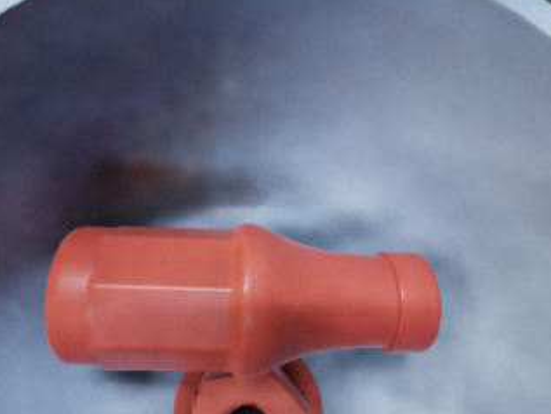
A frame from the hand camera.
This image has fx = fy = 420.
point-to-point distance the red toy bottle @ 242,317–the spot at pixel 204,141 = 0.04 m.
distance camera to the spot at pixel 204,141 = 0.09 m.
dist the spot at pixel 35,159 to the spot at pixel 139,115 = 0.02 m.
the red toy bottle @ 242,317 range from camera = 0.07 m.
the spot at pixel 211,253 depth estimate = 0.08 m.
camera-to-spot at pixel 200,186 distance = 0.10 m.
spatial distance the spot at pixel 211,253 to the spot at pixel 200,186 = 0.03 m.
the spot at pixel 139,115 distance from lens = 0.08 m.
